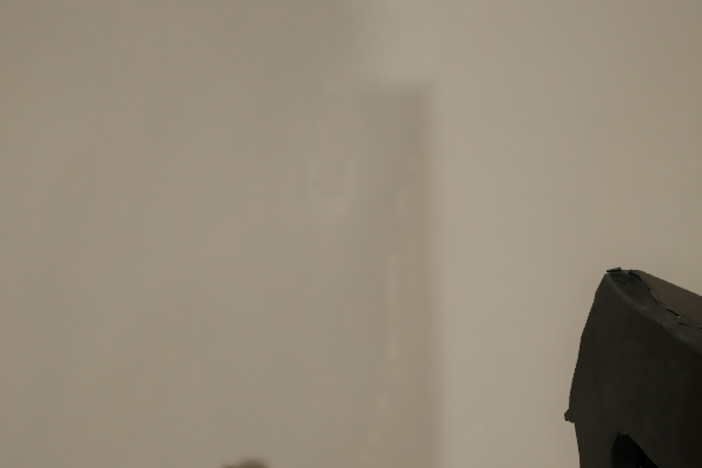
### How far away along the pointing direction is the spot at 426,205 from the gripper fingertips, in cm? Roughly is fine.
roughly 5 cm

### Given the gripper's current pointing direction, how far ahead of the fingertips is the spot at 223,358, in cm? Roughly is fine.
roughly 4 cm

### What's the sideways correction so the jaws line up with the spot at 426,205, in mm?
24 mm right

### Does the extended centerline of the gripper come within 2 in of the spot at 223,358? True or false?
true

